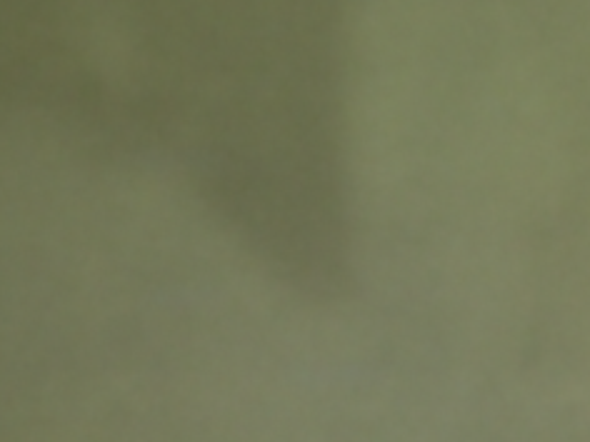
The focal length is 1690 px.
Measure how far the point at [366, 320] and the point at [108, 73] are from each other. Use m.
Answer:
0.053 m.
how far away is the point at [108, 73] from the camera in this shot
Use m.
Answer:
0.253 m.
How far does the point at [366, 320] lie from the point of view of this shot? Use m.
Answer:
0.248 m.
